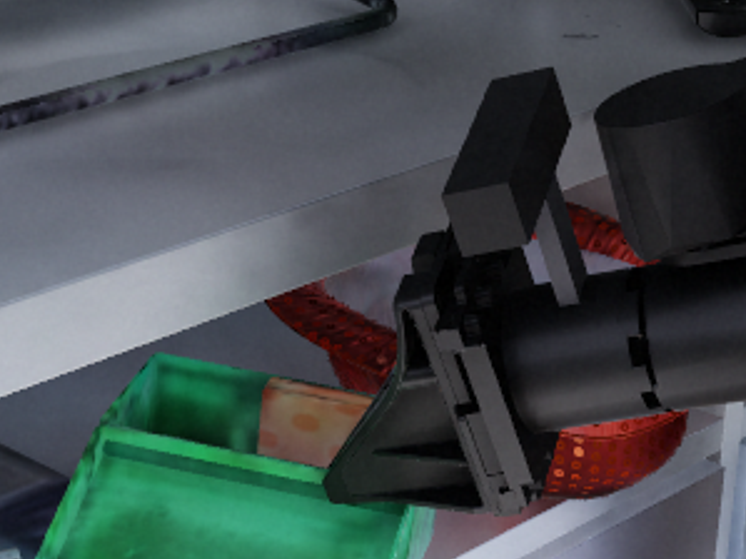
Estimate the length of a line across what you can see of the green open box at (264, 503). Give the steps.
Physical size ≈ 15.7 cm
Edge pixels: (79, 464), (431, 539)
Size in the image = √((431 − 79)² + (539 − 464)²) = 360 px
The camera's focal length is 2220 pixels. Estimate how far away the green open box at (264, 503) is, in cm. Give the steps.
Depth = focal length × physical size / size in the image = 2220 × 15.7 / 360 = 96.8 cm
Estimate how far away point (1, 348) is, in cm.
80.0
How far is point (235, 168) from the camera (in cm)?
93.8
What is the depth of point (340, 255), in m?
0.93
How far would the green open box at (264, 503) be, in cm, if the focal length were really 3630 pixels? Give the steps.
Depth = focal length × physical size / size in the image = 3630 × 15.7 / 360 = 158.3 cm
